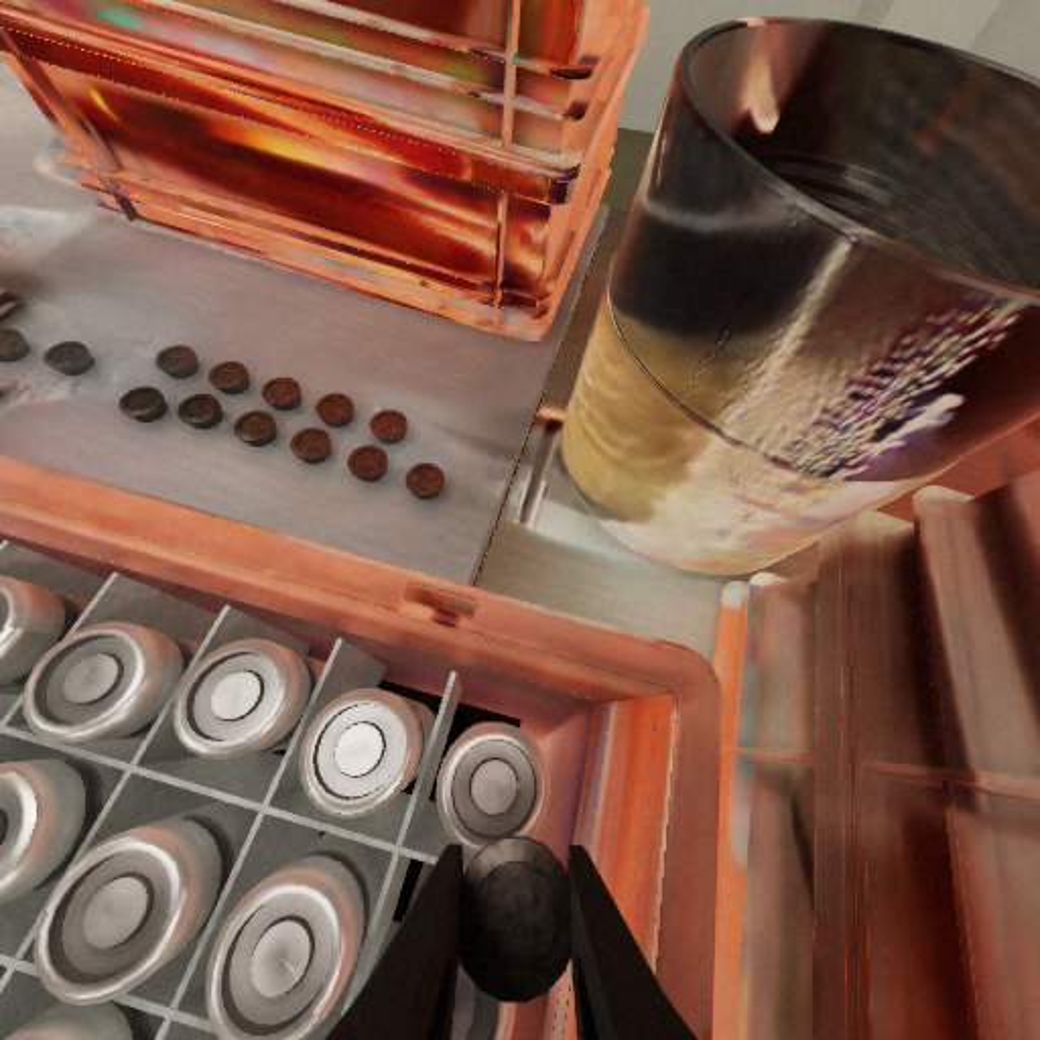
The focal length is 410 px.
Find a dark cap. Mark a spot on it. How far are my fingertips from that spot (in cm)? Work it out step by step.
Where the fingertips would meet: at (515, 867), depth ≈ 8.6 cm
Dark cap: at (527, 884), depth ≈ 8.1 cm
Forward = object depth - fingertip depth = 8.1 - 8.6 = -0.5 cm
Right of the fingertips ≈ 0.2 cm
Down from the fingertips ≈ 0.0 cm
Straight-line distance = √(forward² + right² + down²) = √((-0.5)² + 0.2² + 0.0²) = 0.5 cm
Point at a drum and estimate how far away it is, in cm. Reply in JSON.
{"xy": [707, 413], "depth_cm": 15.8}
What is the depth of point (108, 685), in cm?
11.9
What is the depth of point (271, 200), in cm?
30.0
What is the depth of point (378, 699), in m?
0.124
